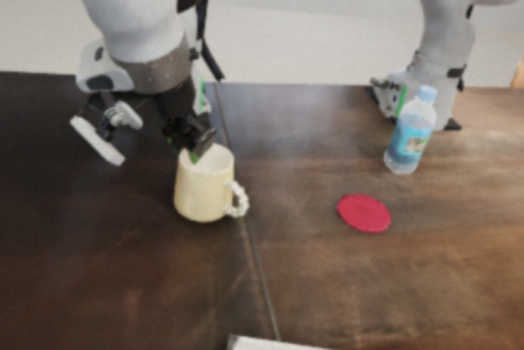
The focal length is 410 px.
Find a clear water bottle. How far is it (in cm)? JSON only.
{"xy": [415, 127], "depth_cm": 74.0}
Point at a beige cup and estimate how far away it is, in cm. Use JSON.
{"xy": [199, 201], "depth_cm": 59.9}
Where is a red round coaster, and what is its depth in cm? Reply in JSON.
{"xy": [366, 210], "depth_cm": 69.6}
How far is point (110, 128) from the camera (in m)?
0.481
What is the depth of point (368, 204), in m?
0.711
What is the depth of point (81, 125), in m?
0.483
